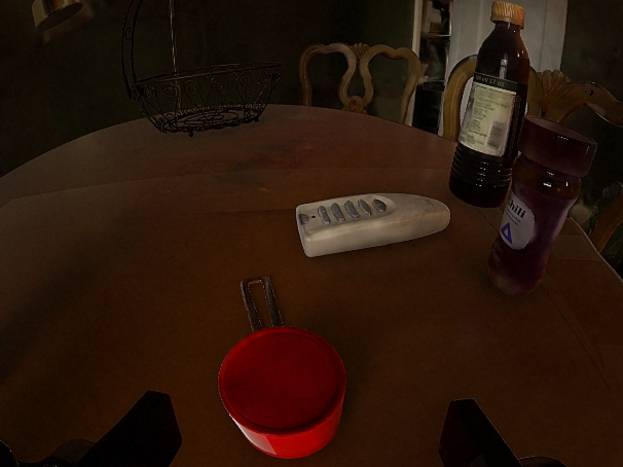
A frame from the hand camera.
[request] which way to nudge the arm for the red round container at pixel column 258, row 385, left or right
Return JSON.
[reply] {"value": "left"}
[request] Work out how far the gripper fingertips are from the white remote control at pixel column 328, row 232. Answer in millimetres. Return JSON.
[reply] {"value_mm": 140}
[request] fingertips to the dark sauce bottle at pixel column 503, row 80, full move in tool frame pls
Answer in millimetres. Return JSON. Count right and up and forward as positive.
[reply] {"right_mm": 163, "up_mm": 181, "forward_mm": 147}
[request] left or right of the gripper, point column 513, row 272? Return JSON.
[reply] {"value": "right"}
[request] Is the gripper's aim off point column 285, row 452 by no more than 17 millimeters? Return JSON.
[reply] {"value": false}
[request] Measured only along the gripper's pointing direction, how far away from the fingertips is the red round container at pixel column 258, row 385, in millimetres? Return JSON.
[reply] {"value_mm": 18}
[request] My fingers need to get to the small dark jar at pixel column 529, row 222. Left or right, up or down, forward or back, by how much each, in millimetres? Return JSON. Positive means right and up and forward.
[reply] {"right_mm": 126, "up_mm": 57, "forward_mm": 74}
